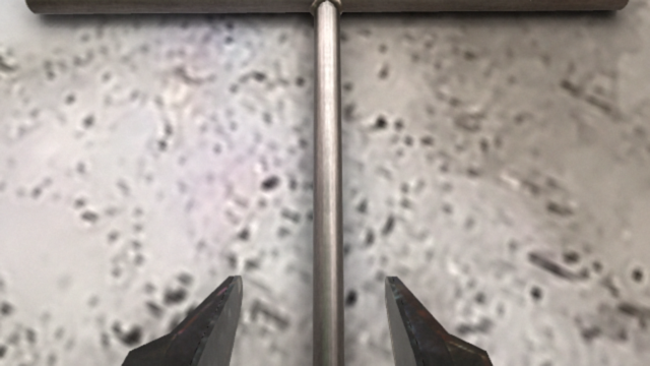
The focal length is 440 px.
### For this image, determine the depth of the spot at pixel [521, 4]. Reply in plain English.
The spot at pixel [521, 4] has a depth from the camera of 0.146 m.

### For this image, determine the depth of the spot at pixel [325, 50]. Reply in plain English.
The spot at pixel [325, 50] has a depth from the camera of 0.138 m.

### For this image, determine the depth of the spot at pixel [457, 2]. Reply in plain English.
The spot at pixel [457, 2] has a depth from the camera of 0.145 m.

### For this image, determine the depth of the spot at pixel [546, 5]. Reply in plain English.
The spot at pixel [546, 5] has a depth from the camera of 0.146 m.

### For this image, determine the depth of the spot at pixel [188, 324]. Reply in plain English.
The spot at pixel [188, 324] has a depth from the camera of 0.083 m.

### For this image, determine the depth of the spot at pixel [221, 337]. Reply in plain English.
The spot at pixel [221, 337] has a depth from the camera of 0.088 m.

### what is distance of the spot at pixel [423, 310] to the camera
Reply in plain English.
The spot at pixel [423, 310] sits 0.089 m from the camera.

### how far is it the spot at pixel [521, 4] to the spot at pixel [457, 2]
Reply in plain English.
The Euclidean distance from the spot at pixel [521, 4] to the spot at pixel [457, 2] measures 0.021 m.

